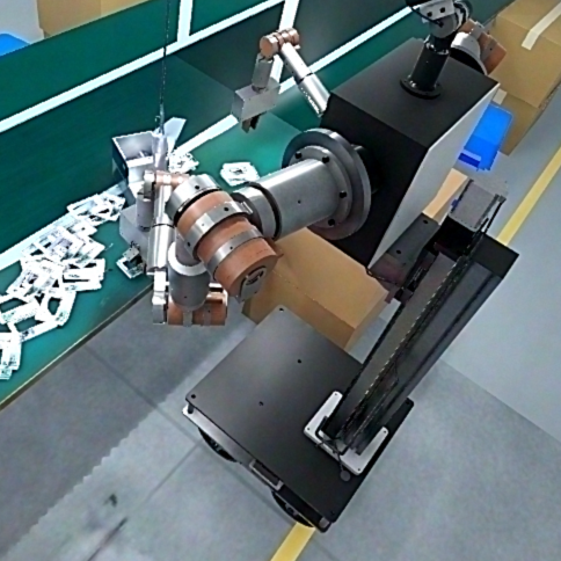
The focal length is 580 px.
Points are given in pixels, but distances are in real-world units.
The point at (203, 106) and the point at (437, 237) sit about 4 ft from each other.
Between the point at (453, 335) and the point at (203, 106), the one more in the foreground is the point at (453, 335).
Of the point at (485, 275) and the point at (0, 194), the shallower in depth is the point at (485, 275).
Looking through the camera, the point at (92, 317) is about 5 ft away.
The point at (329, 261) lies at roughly 6 ft from the camera.
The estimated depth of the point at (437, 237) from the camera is 4 ft.
